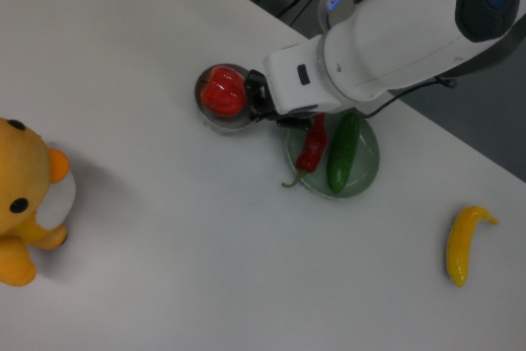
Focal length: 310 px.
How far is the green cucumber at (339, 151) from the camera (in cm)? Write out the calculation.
Actual span ≈ 4.9 cm
Edge pixels: (328, 148), (355, 155)
Span in the image = √((355 − 328)² + (155 − 148)²) = 28 px
Depth = focal length × actual span / span in the image = 310 × 4.9 / 28 = 54.2 cm
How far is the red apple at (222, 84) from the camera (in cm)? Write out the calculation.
Actual span ≈ 7.9 cm
Edge pixels: (222, 65), (224, 116)
Span in the image = √((224 − 222)² + (116 − 65)²) = 51 px
Depth = focal length × actual span / span in the image = 310 × 7.9 / 51 = 48.0 cm
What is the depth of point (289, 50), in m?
0.32
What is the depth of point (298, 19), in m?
1.66
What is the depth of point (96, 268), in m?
0.45
